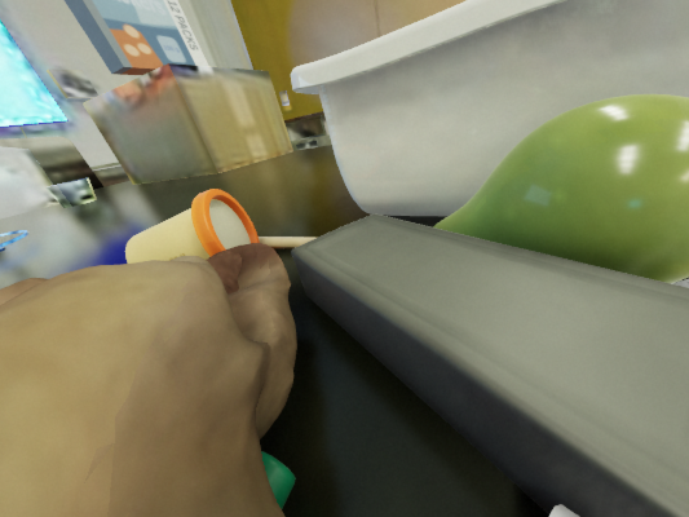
Which sits closer to the camera, the green pear-shaped toy seen at (666, 189) or the surface at (119, 104), in this frame?
Answer: green pear-shaped toy seen at (666, 189)
Compute the norm of the vector from the cardboard box seen at (146, 138) to the green pear-shaped toy seen at (666, 189). (Unit: cm) A rough figure will do.
Answer: 121
The surface at (582, 200) is how far from the camera (cm)? A rough figure will do.
Answer: 6
